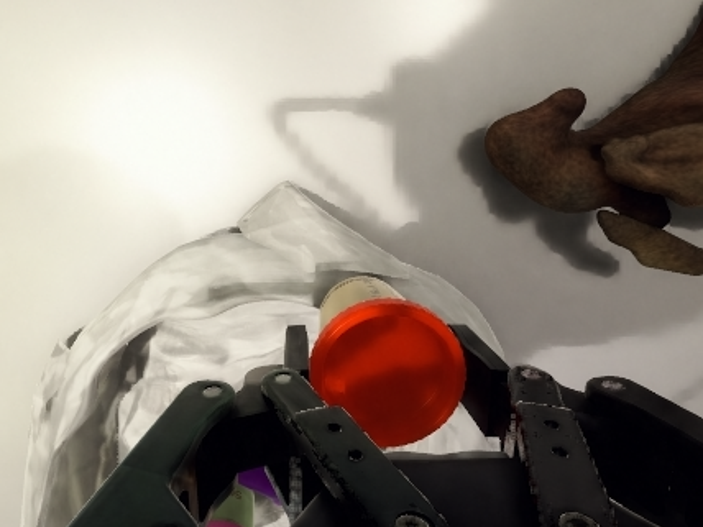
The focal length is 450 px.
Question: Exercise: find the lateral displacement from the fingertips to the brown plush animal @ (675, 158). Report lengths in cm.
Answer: right 14.3 cm

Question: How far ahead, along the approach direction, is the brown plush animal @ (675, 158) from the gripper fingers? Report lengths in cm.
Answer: ~4.6 cm

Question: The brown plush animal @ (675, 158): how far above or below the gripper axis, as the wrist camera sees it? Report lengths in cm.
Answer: up 6.8 cm

